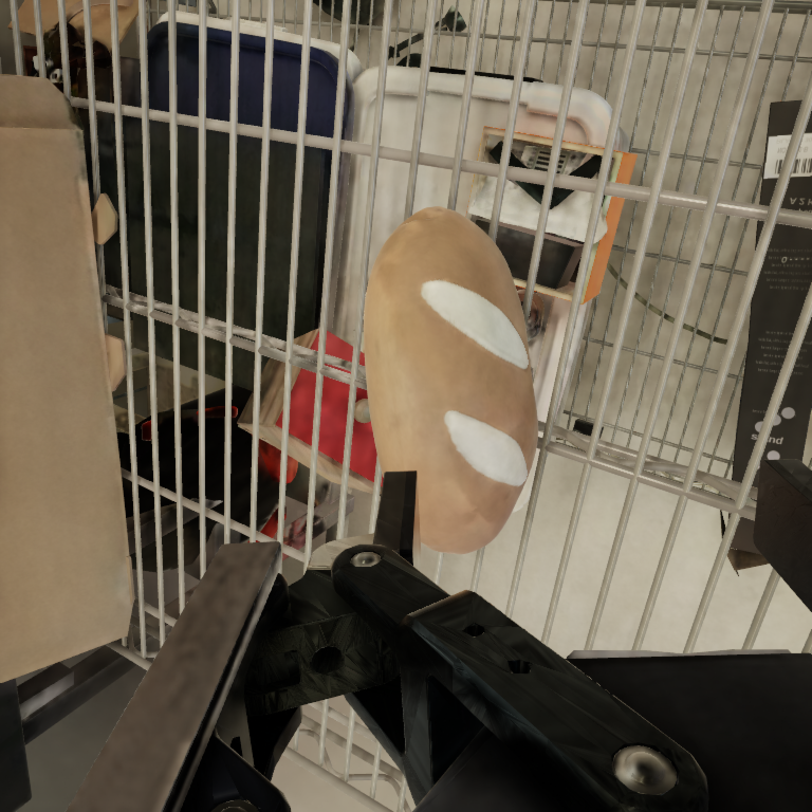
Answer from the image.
- need to line the fingers up with the toy bread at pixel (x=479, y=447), which way, left or right?
- Left.
- how far up or down should you move the gripper, in its own frame, to line up on pixel (x=65, y=277)?
- Up: 1.7 centimetres.
- Sideways, where's pixel (x=442, y=505) compared to the fingertips?
- Left: 3.1 centimetres.
